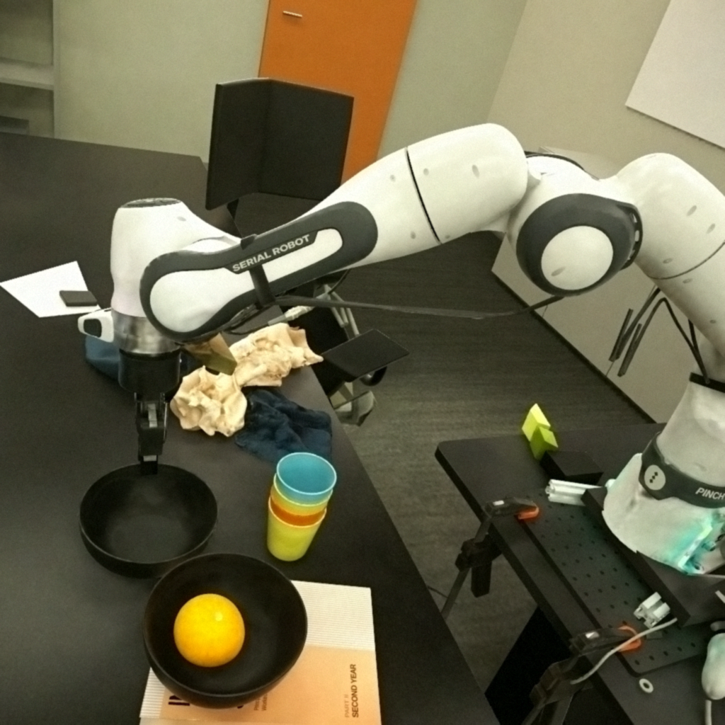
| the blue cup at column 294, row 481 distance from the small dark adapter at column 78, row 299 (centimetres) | 66.7 |
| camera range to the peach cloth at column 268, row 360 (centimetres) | 116.4 |
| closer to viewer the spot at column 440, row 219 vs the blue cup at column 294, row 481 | spot at column 440, row 219 |
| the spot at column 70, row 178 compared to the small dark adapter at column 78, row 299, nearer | small dark adapter at column 78, row 299 |
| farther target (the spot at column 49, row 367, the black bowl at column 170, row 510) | spot at column 49, row 367 |
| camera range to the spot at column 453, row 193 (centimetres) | 64.9 |
